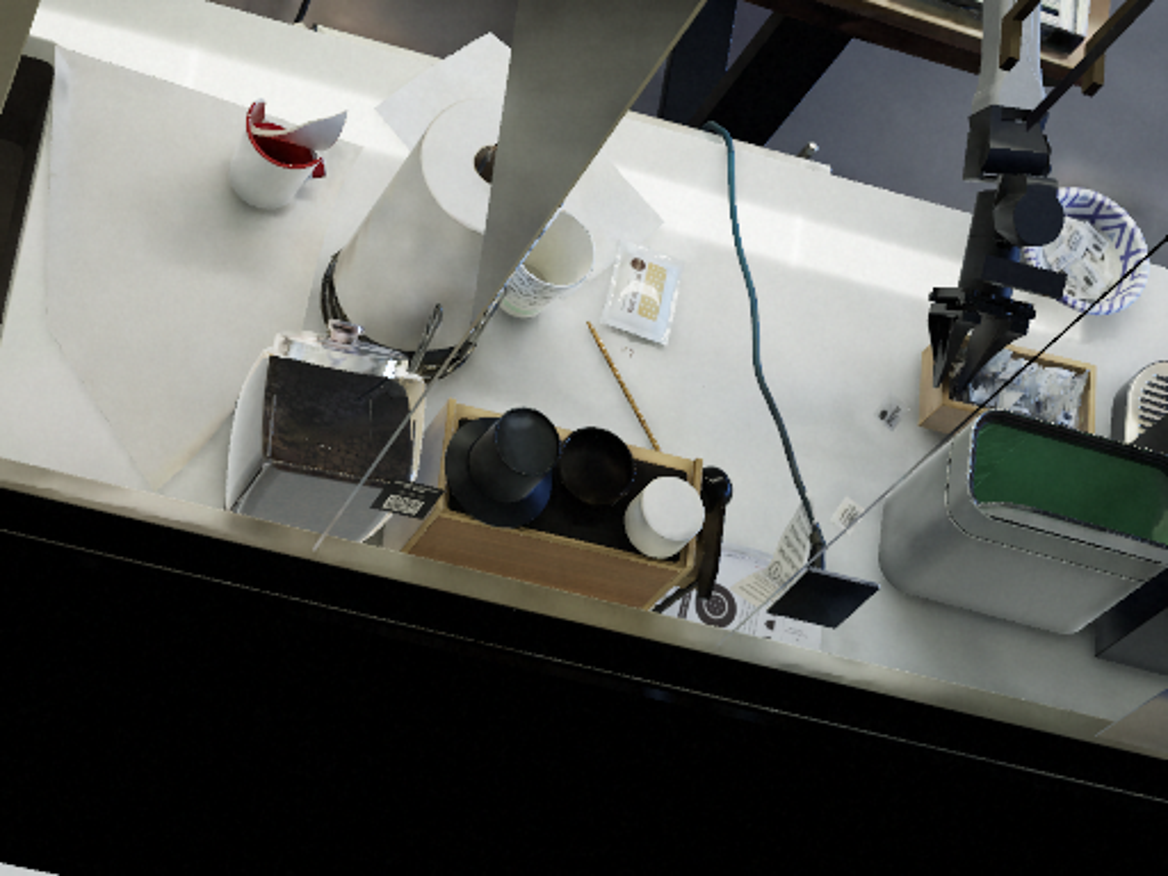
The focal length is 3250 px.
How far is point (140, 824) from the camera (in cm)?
362.1
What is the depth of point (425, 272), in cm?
306.0
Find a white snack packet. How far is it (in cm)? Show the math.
Position in the image: (630, 302)
Edge pixels: (611, 282), (674, 298)
Apparent size = √((674 − 611)² + (298 − 282)²) = 65 px
Physical size ≈ 6.9 cm
Depth = focal length × physical size / apparent size = 3250 × 6.9 / 65 = 345.0 cm
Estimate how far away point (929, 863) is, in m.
3.435
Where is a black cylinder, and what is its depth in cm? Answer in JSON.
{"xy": [585, 471], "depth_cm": 304.9}
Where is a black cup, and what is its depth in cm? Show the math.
Position in the image: (507, 457)
Edge pixels: (484, 524), (514, 408)
Apparent size = √((514 − 484)² + (524 − 408)²) = 120 px
Physical size ≈ 11.6 cm
Depth = focal length × physical size / apparent size = 3250 × 11.6 / 120 = 314.2 cm
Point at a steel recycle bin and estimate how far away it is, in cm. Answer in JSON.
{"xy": [977, 523], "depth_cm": 317.4}
